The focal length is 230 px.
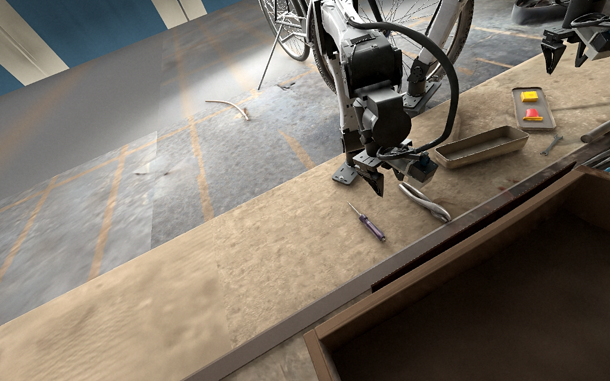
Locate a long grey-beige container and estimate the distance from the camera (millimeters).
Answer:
(476, 145), 711 millimeters

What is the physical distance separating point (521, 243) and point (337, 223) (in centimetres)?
37.7

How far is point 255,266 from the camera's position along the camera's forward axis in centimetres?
62.8

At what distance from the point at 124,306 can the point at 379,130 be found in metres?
0.79

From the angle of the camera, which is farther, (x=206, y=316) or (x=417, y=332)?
(x=206, y=316)

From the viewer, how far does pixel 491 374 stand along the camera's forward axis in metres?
0.29

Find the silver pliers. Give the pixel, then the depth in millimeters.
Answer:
(428, 203), 609 millimeters

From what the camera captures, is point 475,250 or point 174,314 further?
point 174,314

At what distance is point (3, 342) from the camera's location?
0.67 metres

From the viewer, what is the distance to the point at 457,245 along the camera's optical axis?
1.111 feet

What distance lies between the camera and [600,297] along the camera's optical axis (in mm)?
315

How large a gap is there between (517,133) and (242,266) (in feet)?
2.81

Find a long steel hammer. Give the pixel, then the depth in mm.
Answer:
[594,134], 613 mm

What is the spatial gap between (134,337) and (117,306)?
0.13 metres

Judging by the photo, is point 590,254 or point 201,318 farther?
point 201,318

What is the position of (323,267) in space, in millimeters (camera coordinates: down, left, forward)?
(190, -45, 580)

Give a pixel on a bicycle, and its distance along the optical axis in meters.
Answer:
[324,71], 1.139 meters

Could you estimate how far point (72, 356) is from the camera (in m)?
0.59

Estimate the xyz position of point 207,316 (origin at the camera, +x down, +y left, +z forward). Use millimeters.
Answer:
(306, 236, 570)

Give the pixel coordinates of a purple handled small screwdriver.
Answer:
[380,234]

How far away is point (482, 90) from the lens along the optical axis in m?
0.89

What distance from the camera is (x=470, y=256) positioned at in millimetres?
349
